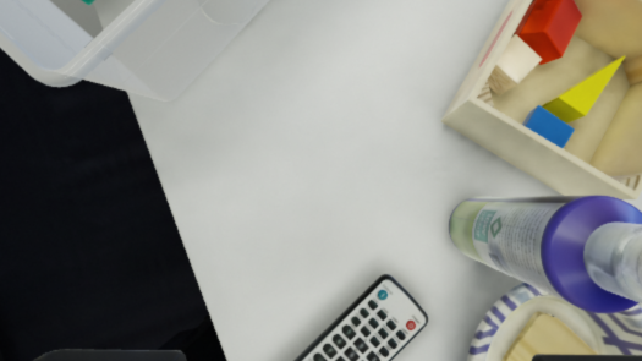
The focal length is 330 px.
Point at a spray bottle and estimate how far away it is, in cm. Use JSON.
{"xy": [531, 241], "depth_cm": 15.3}
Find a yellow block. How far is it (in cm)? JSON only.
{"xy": [570, 100], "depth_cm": 25.4}
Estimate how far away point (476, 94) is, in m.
0.22
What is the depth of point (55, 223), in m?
0.99
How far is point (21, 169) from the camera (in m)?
1.00
